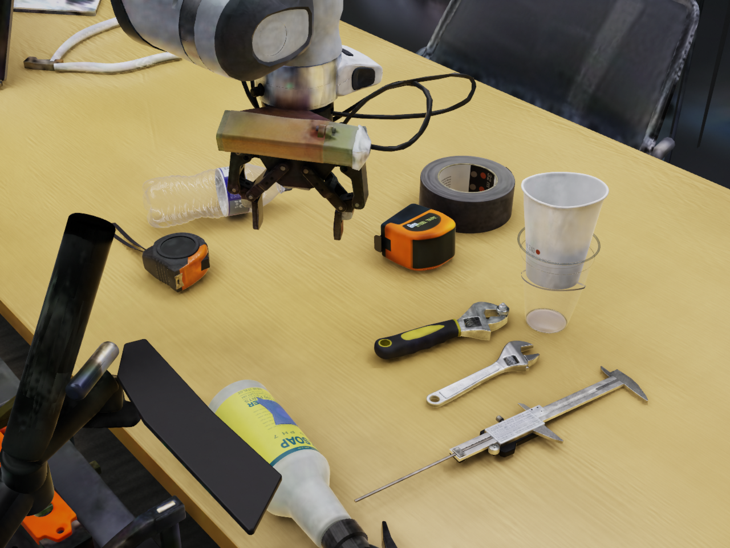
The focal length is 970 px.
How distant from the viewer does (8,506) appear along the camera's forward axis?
1.840 feet

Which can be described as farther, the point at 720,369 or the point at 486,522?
the point at 720,369

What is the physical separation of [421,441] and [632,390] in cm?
23.8

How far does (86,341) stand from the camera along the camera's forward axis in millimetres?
1086

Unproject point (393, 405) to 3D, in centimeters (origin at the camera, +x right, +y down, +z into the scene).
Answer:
(2.9, 13.6, 100.6)

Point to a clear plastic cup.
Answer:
(560, 297)

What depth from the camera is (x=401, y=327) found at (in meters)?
1.115

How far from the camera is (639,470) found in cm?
93.5

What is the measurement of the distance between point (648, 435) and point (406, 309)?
313mm

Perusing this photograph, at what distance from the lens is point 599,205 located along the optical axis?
101.9 cm

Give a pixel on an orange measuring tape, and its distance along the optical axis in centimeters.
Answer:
(407, 229), 119.4 centimeters

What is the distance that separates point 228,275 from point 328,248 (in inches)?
5.43

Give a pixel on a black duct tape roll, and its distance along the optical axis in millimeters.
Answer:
(443, 181), 1337 millimeters

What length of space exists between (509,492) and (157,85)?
3.412 ft

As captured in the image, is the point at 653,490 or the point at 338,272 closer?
the point at 653,490

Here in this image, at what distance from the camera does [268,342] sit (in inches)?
42.85

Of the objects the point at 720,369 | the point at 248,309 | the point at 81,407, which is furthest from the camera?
the point at 248,309

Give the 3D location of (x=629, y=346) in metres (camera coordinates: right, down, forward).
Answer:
(0.297, 0.082, 1.091)

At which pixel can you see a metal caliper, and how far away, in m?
(502, 437), 0.947 m

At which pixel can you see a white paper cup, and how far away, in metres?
(558,203), 1.081 metres

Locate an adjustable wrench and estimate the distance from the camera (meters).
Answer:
(481,326), 1.094 meters

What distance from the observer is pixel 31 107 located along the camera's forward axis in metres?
1.585

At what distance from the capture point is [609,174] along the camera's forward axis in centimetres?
142.0
